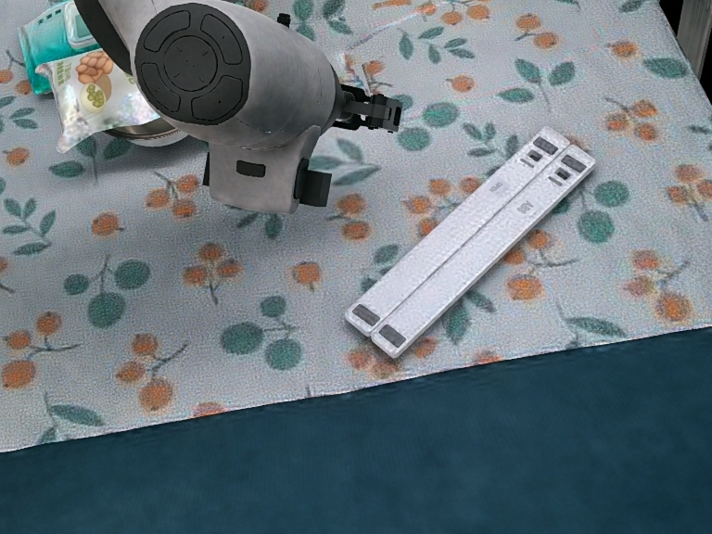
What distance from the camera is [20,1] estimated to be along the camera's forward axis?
121.1 centimetres

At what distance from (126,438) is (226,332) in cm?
12.1

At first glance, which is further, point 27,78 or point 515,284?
point 27,78

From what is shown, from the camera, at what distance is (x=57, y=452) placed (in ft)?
3.036

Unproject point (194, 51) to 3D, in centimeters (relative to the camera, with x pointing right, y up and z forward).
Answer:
(-9.3, 12.4, 66.1)

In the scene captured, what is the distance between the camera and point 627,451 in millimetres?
891

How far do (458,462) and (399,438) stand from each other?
51 millimetres

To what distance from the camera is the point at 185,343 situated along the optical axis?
0.970 metres

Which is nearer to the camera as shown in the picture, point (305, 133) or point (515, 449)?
point (305, 133)

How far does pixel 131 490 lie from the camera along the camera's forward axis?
903 mm

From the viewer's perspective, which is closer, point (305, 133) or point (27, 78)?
point (305, 133)

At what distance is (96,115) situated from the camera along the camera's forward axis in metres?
1.015

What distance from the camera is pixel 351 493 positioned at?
2.915 feet

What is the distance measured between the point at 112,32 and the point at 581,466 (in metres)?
0.476

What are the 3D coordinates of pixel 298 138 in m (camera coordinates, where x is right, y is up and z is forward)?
(-0.039, 0.089, 0.794)

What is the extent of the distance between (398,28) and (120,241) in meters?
0.354

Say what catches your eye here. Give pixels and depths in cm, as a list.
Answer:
- white long box [467,257]: 97.7 cm

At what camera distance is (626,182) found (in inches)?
40.47
